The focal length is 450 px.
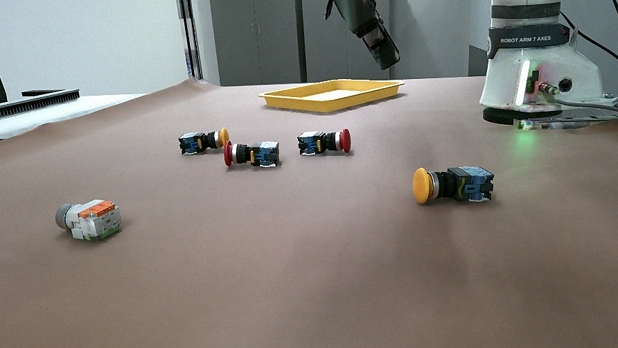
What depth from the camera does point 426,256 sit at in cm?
38.6

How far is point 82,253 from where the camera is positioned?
1.438ft

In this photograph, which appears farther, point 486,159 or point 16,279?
point 486,159

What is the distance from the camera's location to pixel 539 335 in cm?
28.3

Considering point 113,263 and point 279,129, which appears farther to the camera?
point 279,129

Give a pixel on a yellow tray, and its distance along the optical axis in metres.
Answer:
(324,91), 1.353 metres

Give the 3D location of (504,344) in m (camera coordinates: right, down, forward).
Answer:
(0.119, 0.104, 0.278)

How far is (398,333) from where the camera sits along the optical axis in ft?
0.964

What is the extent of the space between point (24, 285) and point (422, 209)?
14.90 inches

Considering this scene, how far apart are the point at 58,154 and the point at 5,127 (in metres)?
0.559

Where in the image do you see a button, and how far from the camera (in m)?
[474, 179], 0.482 m

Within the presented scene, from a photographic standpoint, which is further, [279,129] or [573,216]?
[279,129]

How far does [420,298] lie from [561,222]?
0.635ft

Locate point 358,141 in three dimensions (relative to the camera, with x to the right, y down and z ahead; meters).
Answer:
(0.085, -0.057, 0.781)

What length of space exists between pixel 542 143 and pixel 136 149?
0.687 metres

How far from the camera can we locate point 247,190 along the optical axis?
576 millimetres

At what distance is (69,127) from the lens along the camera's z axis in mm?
1028

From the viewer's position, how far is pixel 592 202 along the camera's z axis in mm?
470

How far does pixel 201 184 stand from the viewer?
613 mm
